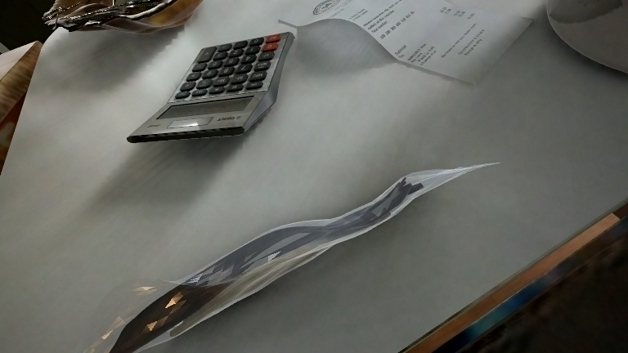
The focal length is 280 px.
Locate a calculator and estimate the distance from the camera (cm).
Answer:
(238, 94), 22.3 cm

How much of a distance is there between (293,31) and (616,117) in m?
0.26

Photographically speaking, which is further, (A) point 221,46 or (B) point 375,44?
(A) point 221,46

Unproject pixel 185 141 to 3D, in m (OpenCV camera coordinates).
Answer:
(-0.110, -0.030, 0.236)

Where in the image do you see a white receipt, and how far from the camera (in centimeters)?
[437, 42], 21.6 centimeters

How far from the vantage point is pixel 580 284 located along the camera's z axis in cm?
28.2

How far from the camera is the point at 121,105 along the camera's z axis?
0.30 meters

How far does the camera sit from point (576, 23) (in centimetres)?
16.5

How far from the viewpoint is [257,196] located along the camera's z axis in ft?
0.60

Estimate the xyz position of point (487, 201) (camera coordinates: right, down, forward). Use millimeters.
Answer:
(90, 13, 143)

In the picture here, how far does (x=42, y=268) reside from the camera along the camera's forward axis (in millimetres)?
201

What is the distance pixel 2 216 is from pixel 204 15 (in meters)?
0.31

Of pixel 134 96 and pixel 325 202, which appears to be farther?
pixel 134 96

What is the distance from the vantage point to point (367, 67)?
22.5cm

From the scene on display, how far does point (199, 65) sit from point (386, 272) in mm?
249

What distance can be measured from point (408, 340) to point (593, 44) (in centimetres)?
19.6

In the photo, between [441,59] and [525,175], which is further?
[441,59]

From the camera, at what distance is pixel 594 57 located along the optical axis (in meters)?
0.16

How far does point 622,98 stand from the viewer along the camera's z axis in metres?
0.15
